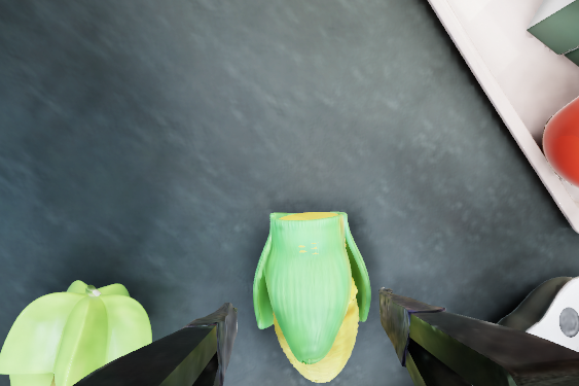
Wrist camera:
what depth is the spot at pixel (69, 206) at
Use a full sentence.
The distance from the camera to the spot at pixel (69, 206) comes out to 15.8 cm.

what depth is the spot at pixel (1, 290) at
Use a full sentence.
The distance from the camera to the spot at pixel (1, 290) comes out to 16.0 cm.

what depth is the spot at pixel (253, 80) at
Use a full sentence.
The distance from the camera to the spot at pixel (253, 80) comes out to 15.9 cm.

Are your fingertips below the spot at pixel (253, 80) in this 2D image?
Yes.

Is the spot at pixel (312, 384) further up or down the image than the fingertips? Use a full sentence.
The spot at pixel (312, 384) is further down in the image.

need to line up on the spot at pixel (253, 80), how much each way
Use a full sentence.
The end effector points straight at the spot at pixel (253, 80) after shifting 2.3 cm to the left and 8.8 cm up.

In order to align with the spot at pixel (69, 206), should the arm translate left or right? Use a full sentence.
Measured against the claw, the spot at pixel (69, 206) lies left.

